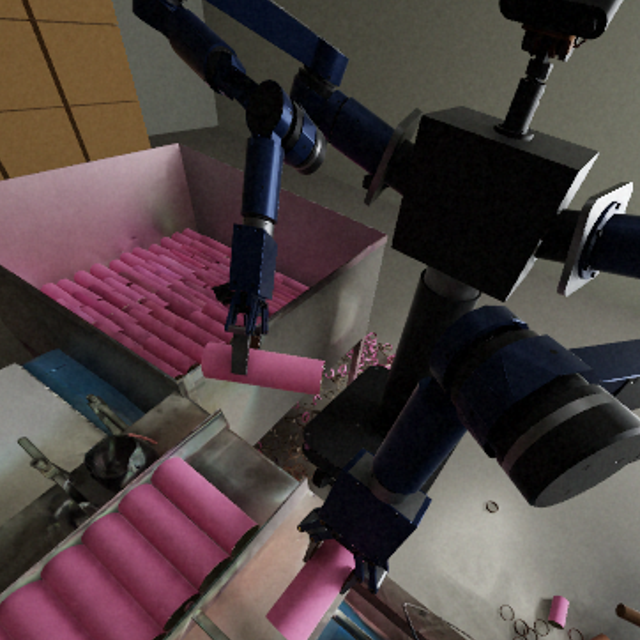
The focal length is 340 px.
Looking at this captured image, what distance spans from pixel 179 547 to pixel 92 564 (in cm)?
11.2

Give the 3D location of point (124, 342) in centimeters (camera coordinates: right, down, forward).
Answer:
(-57.0, 10.3, 109.6)

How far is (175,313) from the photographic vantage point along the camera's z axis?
1243 mm

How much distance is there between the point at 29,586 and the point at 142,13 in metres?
0.850

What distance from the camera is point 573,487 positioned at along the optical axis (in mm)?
138

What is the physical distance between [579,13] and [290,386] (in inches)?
24.94

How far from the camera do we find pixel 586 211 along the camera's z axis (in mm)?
571

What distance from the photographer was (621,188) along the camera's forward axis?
60.6 cm

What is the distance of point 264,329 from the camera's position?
547 millimetres

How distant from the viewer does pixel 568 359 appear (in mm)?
155

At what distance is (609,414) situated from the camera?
126 millimetres

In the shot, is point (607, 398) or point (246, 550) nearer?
point (607, 398)

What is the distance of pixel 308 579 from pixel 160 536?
0.219m

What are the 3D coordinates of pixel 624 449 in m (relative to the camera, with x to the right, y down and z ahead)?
(0.136, 0.058, 0.127)

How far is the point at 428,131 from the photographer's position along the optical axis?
2.327 ft

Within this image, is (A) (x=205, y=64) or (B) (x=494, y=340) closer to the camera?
(B) (x=494, y=340)

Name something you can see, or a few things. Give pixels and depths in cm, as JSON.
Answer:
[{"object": "pink roll", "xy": [310, 603], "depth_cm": 30.7}]
